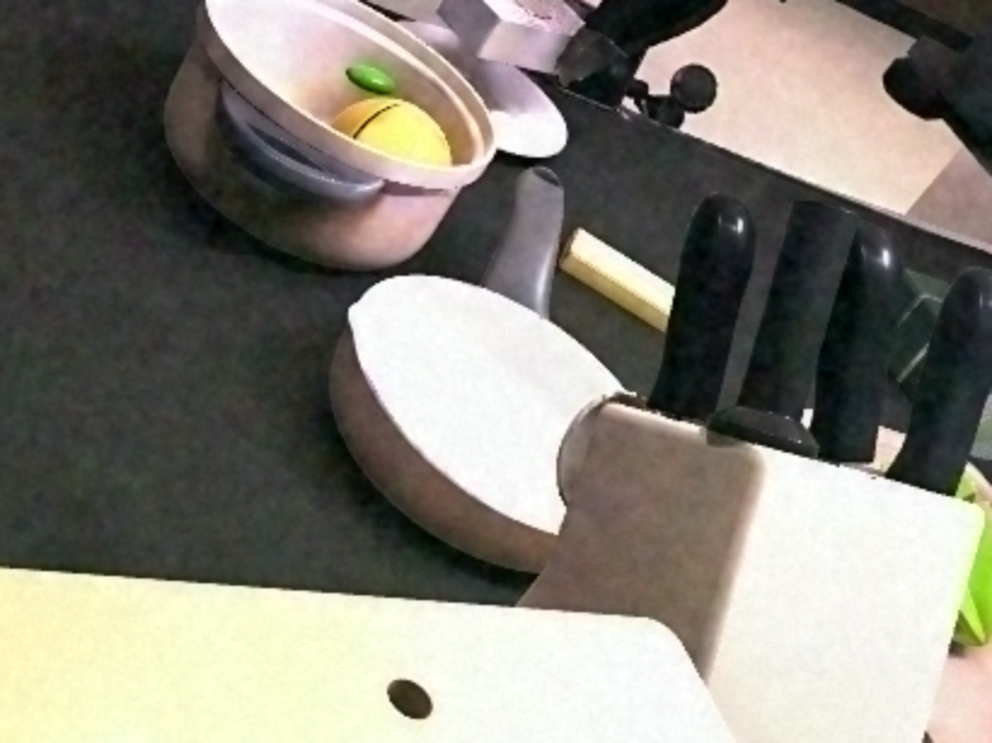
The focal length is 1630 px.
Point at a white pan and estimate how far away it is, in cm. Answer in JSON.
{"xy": [410, 369], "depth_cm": 55.4}
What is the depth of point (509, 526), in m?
0.474
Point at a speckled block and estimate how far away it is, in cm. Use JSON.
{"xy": [504, 18], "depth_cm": 70.3}
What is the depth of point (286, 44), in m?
0.629
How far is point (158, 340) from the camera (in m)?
0.499
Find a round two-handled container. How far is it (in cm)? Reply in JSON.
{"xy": [281, 153], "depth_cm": 53.4}
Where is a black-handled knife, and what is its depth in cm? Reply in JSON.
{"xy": [702, 325], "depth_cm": 38.0}
